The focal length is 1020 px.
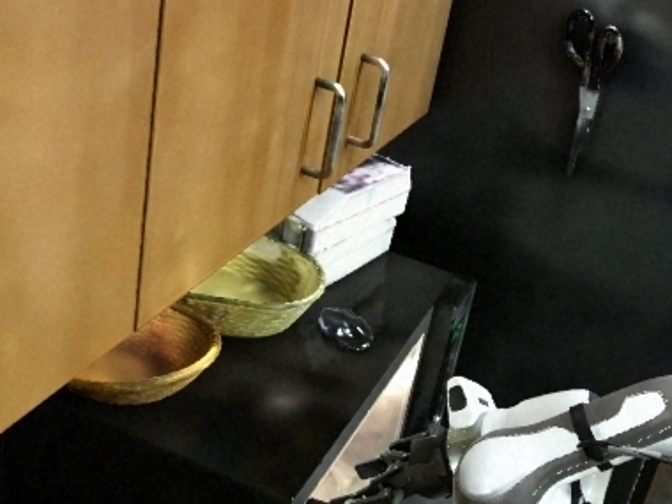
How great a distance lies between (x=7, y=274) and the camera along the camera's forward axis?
656 mm

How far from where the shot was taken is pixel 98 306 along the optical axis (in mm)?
776

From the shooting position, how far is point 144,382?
38.95 inches

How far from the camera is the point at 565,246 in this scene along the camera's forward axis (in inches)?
55.78

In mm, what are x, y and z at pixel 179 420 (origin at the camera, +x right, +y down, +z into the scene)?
(-161, 173, 1051)

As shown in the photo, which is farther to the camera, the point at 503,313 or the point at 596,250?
the point at 503,313

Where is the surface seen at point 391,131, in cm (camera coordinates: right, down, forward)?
(7.1, -15.3, 128.7)

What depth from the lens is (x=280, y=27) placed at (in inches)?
35.16

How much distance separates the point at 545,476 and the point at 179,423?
1.211 ft

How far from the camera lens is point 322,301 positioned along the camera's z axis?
1.296 meters

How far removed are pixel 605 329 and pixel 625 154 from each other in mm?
260

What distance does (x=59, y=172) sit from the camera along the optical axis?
0.668 metres

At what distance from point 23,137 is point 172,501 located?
20.66 inches

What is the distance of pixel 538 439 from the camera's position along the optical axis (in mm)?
973

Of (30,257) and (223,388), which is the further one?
(223,388)

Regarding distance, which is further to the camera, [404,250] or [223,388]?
[404,250]

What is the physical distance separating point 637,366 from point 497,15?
528 millimetres
